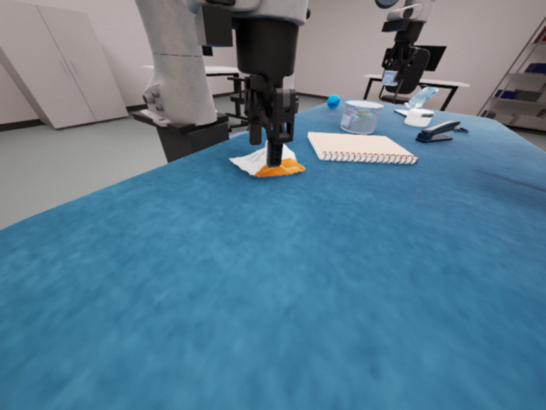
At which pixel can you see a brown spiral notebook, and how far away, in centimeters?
(334, 149), 38.6 centimeters

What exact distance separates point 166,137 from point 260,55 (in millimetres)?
421

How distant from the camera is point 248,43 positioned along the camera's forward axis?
20.0 centimetres

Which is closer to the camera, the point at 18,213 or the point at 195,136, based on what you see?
the point at 195,136

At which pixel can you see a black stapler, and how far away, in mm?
[429,132], 473 mm

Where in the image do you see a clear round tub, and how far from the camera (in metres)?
(353, 126), 0.515 metres

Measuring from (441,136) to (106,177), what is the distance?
7.344 ft

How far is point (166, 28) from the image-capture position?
36.0cm

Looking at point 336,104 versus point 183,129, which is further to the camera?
point 336,104

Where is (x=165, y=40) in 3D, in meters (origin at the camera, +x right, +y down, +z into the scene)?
(-0.221, -0.336, 0.372)

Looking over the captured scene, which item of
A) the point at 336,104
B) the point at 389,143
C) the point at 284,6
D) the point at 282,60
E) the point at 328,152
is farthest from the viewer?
the point at 336,104

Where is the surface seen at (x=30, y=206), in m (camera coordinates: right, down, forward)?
(-1.709, 0.008, 1.276)

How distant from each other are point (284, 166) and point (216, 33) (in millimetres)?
186

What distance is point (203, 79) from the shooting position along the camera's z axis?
0.447 metres

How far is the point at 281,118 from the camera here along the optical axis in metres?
0.216

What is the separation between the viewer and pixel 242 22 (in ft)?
0.634

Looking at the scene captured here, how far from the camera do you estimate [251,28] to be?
7.52 inches

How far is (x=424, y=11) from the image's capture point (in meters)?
0.582

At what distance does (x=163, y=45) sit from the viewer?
0.377 metres
